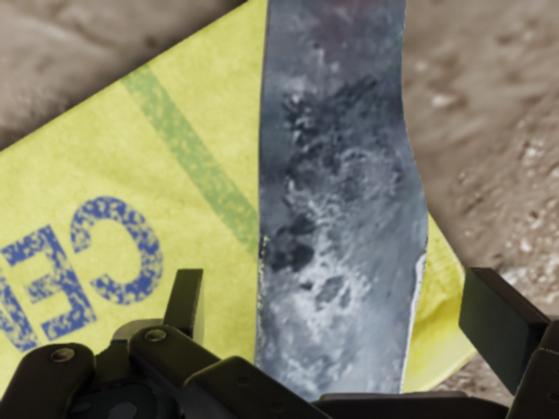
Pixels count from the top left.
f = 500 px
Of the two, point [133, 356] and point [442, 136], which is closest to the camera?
point [133, 356]

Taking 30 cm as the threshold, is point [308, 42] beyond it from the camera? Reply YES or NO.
NO

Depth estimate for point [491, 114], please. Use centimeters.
around 21.1 cm

